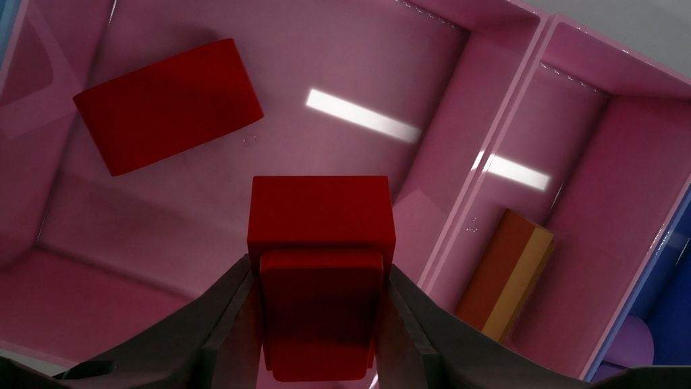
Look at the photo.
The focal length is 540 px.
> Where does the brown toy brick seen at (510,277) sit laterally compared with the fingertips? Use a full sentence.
I need to move sideways to line up with the brown toy brick seen at (510,277), and the move is 79 millimeters to the right.
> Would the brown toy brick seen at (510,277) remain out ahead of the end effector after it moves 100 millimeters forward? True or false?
False.
